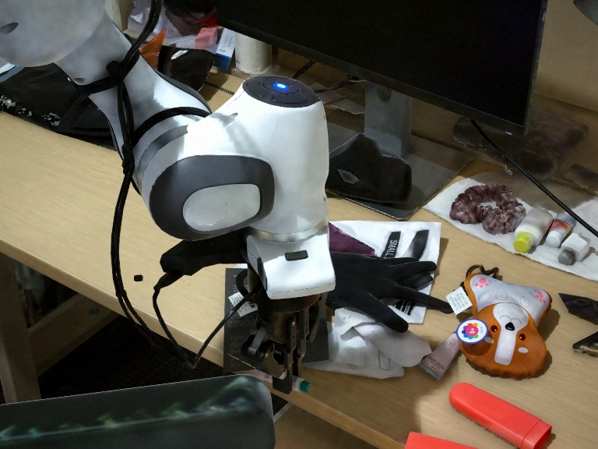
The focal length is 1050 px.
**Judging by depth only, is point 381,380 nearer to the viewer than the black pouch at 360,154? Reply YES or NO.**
YES

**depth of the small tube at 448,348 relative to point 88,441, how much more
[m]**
0.80

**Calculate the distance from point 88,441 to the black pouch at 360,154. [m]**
1.09

